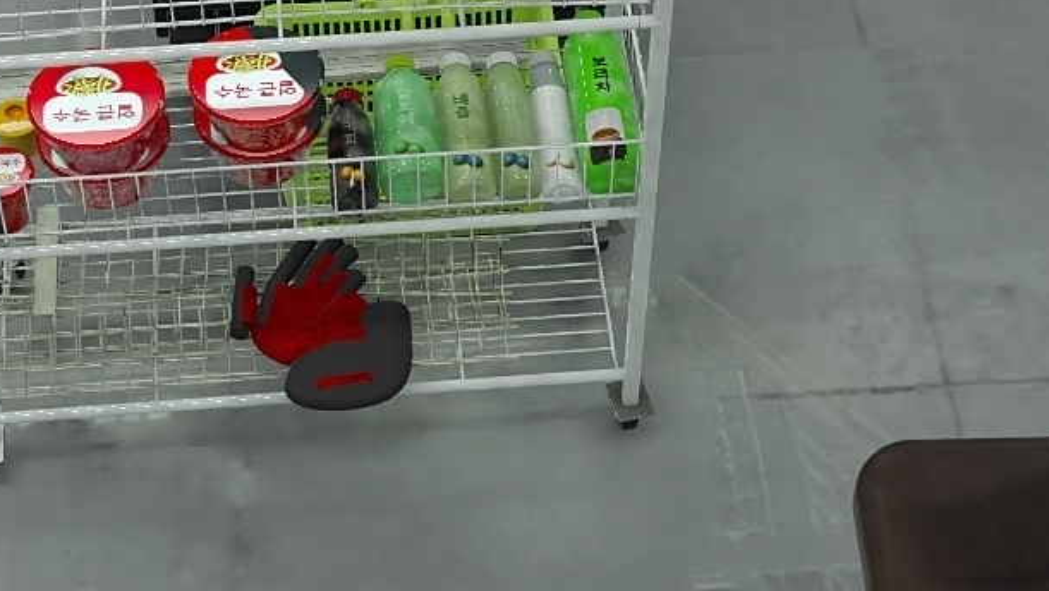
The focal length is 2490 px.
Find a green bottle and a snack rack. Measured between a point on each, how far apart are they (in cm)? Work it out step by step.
Green bottle: at (399, 103), depth ≈ 244.9 cm
Snack rack: at (630, 392), depth ≈ 264.7 cm
Offset across the image ≈ 39.3 cm
Depth offset = 264.7 - 244.9 = 19.8 cm
Total distance = √(offset across the image² + depth offset²) = √(39.3² + 19.8²) = 44.0 cm
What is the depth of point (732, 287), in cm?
284.6
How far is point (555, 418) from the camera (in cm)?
272.4
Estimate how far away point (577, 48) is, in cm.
250.4
